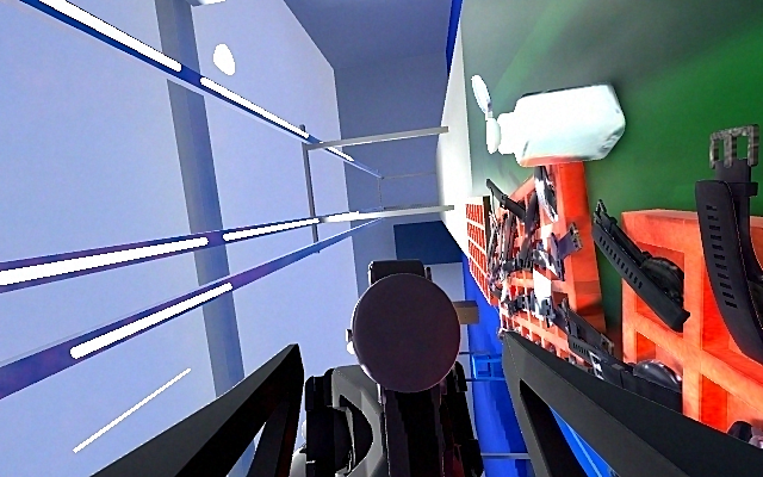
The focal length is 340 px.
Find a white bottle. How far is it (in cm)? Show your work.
Position in the image: (547, 123)
Opposite edges: (545, 164), (549, 89)
Apparent span = sqrt((549 - 545)^2 + (164 - 89)^2) = 75 px
True span ≈ 7.3 cm
Distance = focal length * true span / apparent span = 340 * 7.3 / 75 = 33.1 cm
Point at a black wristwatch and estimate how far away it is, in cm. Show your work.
Position in the image: (733, 260)
Opposite edges: (726, 128), (731, 336)
Apparent span = sqrt((731 - 726)^2 + (336 - 128)^2) = 208 px
True span ≈ 11.0 cm
Distance = focal length * true span / apparent span = 340 * 11.0 / 208 = 18.0 cm
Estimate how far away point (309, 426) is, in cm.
20.7
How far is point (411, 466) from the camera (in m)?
0.123
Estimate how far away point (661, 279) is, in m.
0.237
